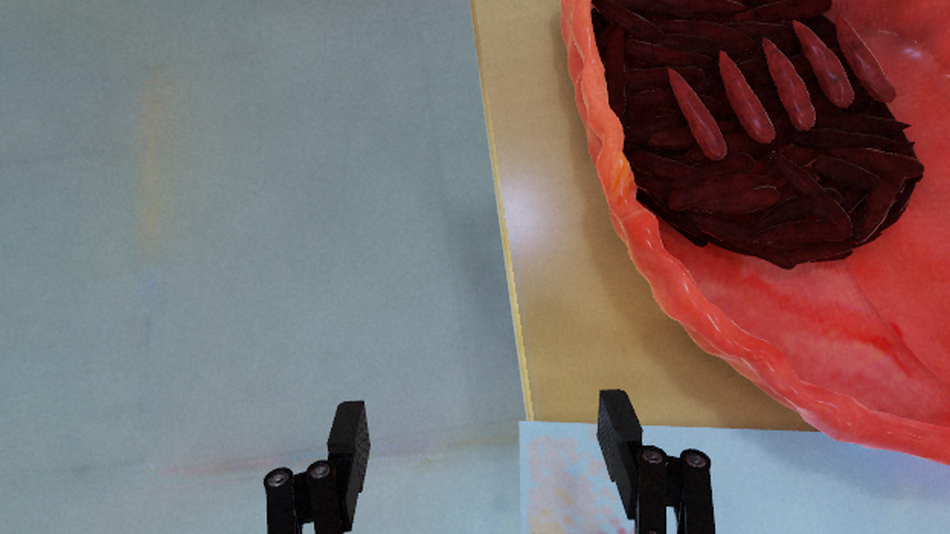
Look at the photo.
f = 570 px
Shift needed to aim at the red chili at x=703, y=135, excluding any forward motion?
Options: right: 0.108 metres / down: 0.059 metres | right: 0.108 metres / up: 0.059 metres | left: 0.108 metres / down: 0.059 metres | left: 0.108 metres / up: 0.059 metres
right: 0.108 metres / up: 0.059 metres
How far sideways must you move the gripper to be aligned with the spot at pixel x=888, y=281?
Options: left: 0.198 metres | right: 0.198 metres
right: 0.198 metres
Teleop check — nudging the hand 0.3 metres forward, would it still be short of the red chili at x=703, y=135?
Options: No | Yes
No
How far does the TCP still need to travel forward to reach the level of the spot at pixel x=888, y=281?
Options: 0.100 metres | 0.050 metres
0.100 metres
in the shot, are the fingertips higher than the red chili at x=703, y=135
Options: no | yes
no
